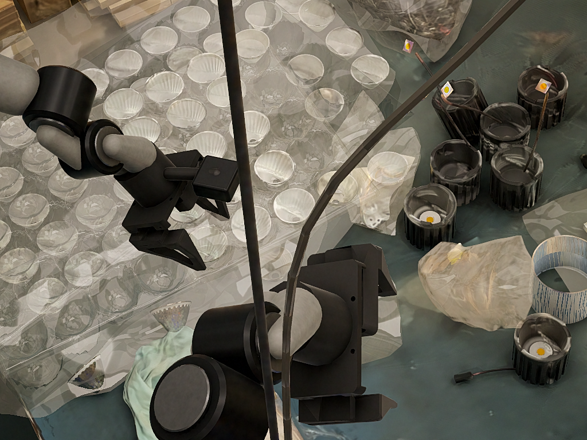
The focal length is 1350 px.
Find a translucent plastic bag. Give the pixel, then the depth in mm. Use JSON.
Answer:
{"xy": [505, 275], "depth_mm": 1442}

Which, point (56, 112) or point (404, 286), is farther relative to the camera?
point (404, 286)

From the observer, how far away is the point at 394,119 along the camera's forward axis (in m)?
0.575

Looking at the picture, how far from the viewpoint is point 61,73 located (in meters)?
1.354

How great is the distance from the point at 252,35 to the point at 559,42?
40.5 centimetres

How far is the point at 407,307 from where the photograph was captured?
1556 millimetres

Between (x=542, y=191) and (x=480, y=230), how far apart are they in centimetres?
9.5

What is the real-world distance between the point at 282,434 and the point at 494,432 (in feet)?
0.750

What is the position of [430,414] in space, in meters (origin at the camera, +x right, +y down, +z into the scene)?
(0.149, 0.212, 1.476)

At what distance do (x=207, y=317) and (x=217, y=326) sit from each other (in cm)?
1.5

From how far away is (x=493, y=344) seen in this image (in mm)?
1520

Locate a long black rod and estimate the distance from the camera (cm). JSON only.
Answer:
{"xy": [250, 226], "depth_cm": 65.8}

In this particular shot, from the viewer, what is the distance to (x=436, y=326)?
5.049 ft

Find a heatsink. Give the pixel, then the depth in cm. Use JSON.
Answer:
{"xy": [513, 165], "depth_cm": 163.2}

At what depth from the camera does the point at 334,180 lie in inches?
24.00

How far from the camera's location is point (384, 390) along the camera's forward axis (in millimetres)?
1497

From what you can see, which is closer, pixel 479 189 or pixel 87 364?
pixel 87 364

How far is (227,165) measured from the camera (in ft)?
4.631

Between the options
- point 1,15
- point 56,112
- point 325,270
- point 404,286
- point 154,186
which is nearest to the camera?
point 325,270

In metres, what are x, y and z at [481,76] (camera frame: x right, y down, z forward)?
(0.243, -0.185, 1.749)
